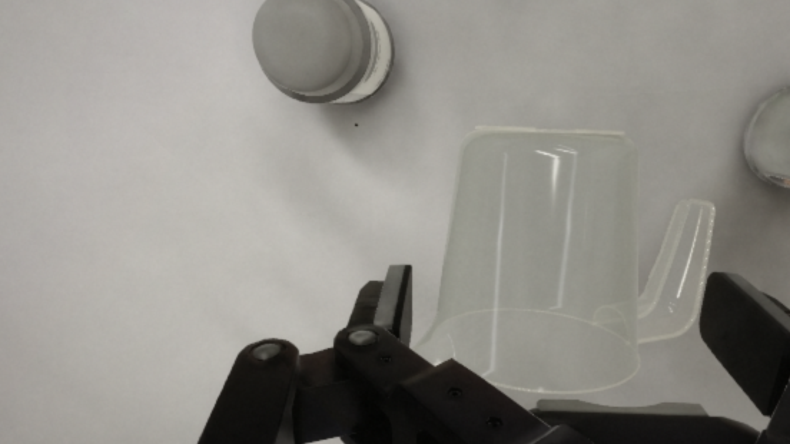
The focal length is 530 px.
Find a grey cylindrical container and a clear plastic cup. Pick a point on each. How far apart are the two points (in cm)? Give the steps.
Grey cylindrical container: at (301, 46), depth ≈ 15.5 cm
Clear plastic cup: at (517, 241), depth ≈ 17.2 cm
Gap in the image plane ≈ 8.8 cm
Depth gap = 17.2 - 15.5 = 1.7 cm
Distance = √(gap in the image plane² + depth gap²) = √(8.8² + 1.7²) = 9.0 cm
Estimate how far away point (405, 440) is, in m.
0.092
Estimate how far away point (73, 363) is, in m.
0.264
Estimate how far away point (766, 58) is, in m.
0.221
